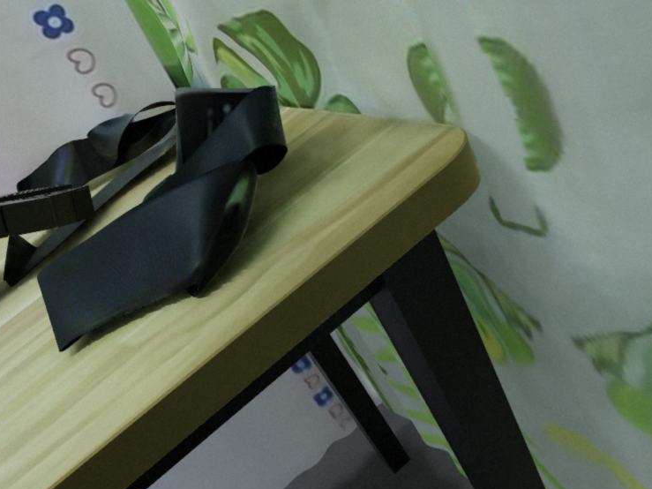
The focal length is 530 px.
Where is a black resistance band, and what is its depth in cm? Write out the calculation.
Position in the image: (131, 246)
Endpoints: (81, 337), (268, 85)
Size in the image = sqrt((268 - 81)^2 + (337 - 85)^2) = 314 px
True size: about 17.6 cm
Distance = focal length * true size / size in the image = 530 * 17.6 / 314 = 29.7 cm
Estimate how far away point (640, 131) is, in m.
0.19
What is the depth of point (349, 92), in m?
0.33
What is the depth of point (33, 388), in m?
0.28
